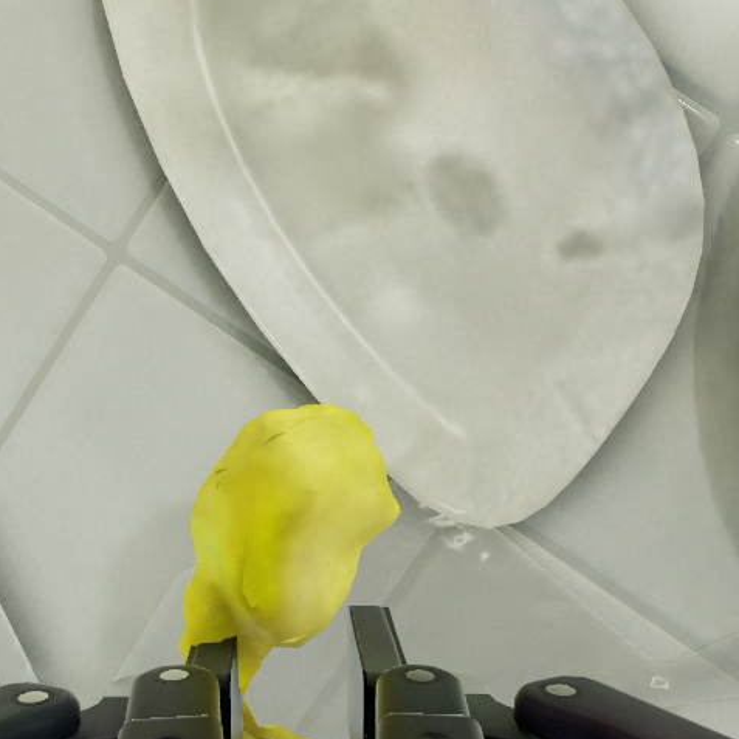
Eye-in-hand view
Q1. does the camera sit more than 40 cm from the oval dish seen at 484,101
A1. no

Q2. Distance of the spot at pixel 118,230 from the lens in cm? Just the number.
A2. 28.4

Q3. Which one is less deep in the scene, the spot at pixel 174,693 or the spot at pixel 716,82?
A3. spot at pixel 174,693

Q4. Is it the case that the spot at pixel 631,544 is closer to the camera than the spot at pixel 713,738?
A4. no

